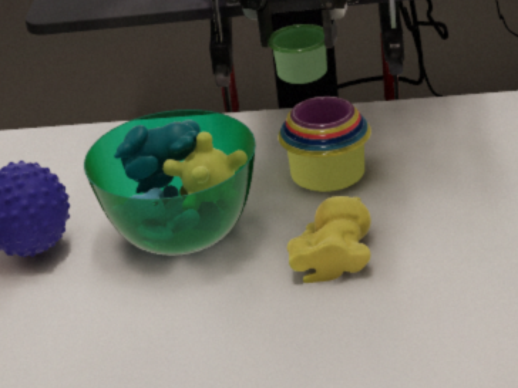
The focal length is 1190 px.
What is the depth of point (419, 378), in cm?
86.2
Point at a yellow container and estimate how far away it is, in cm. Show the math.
Location: (330, 174)
Edge pixels: (289, 162), (364, 155)
Span in pixels = √((364 − 289)² + (162 − 155)²) = 75 px
Actual span ≈ 6.9 cm
Distance = focal length × actual span ÷ span in pixels = 1190 × 6.9 ÷ 75 = 109.5 cm
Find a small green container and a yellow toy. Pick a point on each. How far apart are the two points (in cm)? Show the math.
Small green container: pixel (303, 41), depth ≈ 107.7 cm
Yellow toy: pixel (332, 238), depth ≈ 97.7 cm
Offset across the image ≈ 16.8 cm
Depth offset = 107.7 − 97.7 = 10.0 cm
Total distance = √(offset across the image² + depth offset²) = √(16.8² + 10.0²) = 19.6 cm
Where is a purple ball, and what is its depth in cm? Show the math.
Location: (33, 212)
Edge pixels: (21, 160), (21, 257)
Span in pixels = 257 − 160 = 97 px
Actual span ≈ 8.5 cm
Distance = focal length × actual span ÷ span in pixels = 1190 × 8.5 ÷ 97 = 104.3 cm
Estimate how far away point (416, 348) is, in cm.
89.1
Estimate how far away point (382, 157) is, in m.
1.140
